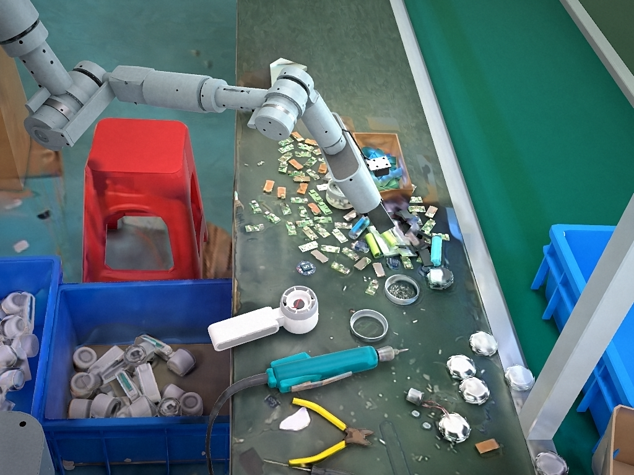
How far is the shiny silver disc near 448,427 from me, looking through this camera? Answer in a sentence.
=> By my estimate, the shiny silver disc near 448,427 is 100.5 cm from the camera.
Is the distance from the camera to the red plastic stool near 158,156 smaller than the distance from the camera to the teal electric screwdriver near 282,375? Return a boolean.
=> false
How far does the spot at pixel 421,260 lie from the point of view of this shot? Answer in a sentence.
=> The estimated depth of the spot at pixel 421,260 from the camera is 125.1 cm.
How far into the scene is the spot at pixel 324,237, counting from the camera? Answer in a sentence.
=> From the viewpoint of this photo, the spot at pixel 324,237 is 128.0 cm away.
Between the shiny silver disc near 448,427 and the teal electric screwdriver near 282,375, how far is it? Reply in plain English.
=> Straight-line distance, the teal electric screwdriver near 282,375 to the shiny silver disc near 448,427: 24.2 cm.
Of the spot at pixel 478,318 and the spot at pixel 428,132, is the latter farther from the camera? Return a boolean.
=> true
Any idea how far the red plastic stool near 158,156 is from the white handheld fan near 259,325? Reply in plain English.
=> Straight-line distance, the red plastic stool near 158,156 to the white handheld fan near 259,325: 90.5 cm.
